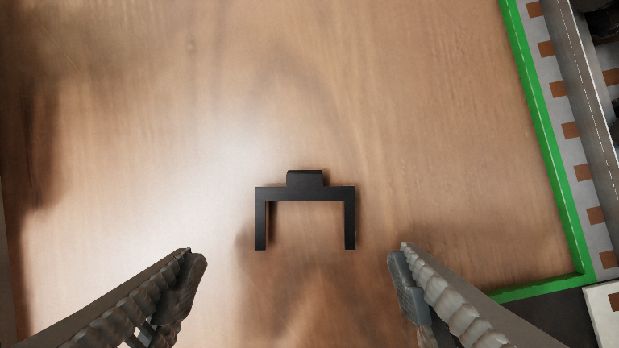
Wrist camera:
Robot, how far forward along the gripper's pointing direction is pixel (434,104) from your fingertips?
6.4 cm
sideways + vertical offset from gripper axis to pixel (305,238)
0.4 cm to the right; 1.2 cm down
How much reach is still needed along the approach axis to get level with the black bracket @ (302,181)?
3.3 cm
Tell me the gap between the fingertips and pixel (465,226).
9.8 cm
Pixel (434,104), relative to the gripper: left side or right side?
Right
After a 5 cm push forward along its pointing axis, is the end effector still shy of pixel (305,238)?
No
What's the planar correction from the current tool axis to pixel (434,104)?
8.0 cm to the right; 5.3 cm up
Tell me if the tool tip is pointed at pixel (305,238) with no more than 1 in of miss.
Yes
